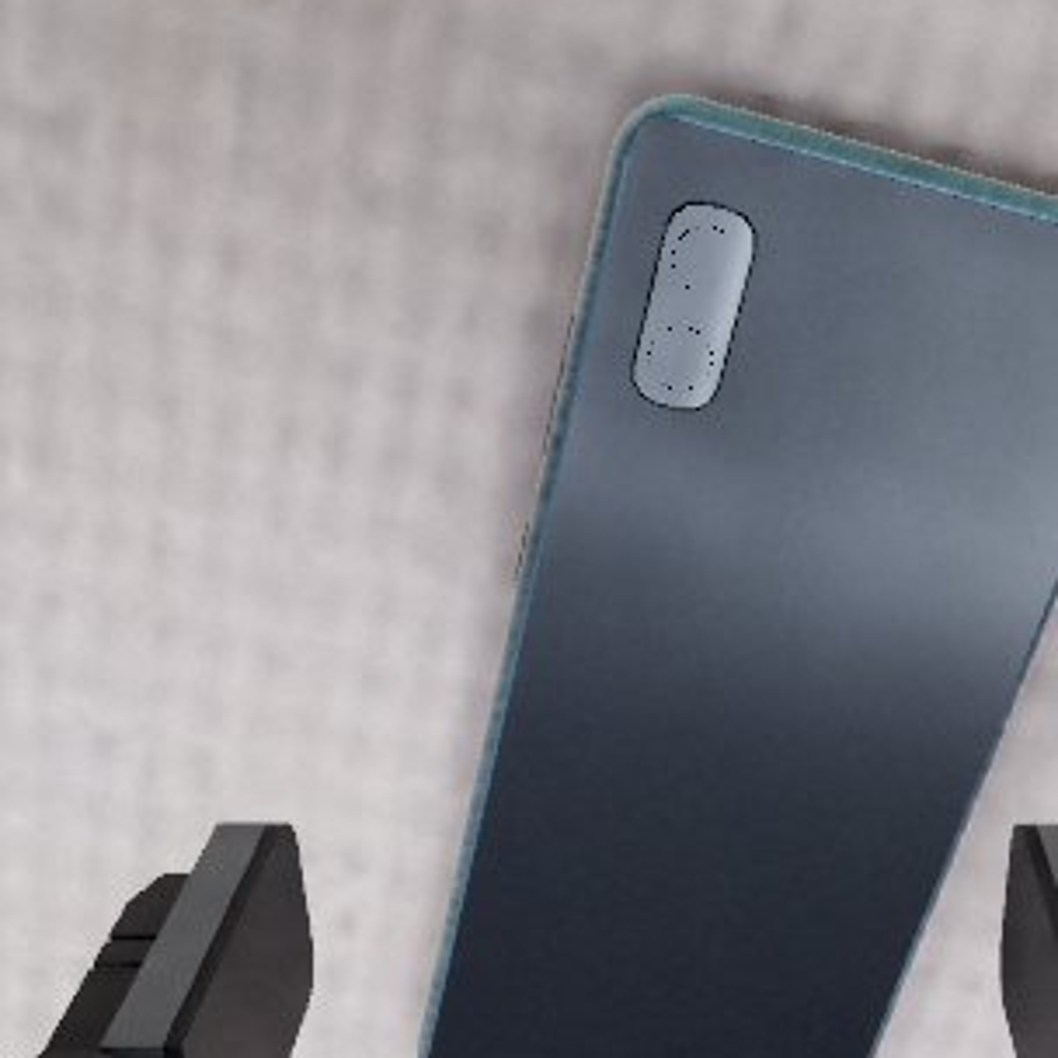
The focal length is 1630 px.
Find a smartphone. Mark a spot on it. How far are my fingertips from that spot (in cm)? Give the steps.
Where the fingertips would meet: pixel (656, 888), depth ~ 17.0 cm
Smartphone: pixel (784, 488), depth ~ 21.9 cm
Forward = object depth - fingertip depth = 21.9 - 17.0 = 4.9 cm
Right of the fingertips ~ 1.5 cm
Down from the fingertips ~ -4.9 cm
Straight-line distance = sqrt(forward**2 + right**2 + down**2) = sqrt(4.9**2 + 1.5**2 + (-4.9)**2) = 7.1 cm
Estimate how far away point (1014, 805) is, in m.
0.26
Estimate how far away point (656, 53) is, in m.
0.20
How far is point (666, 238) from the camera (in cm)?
20.3
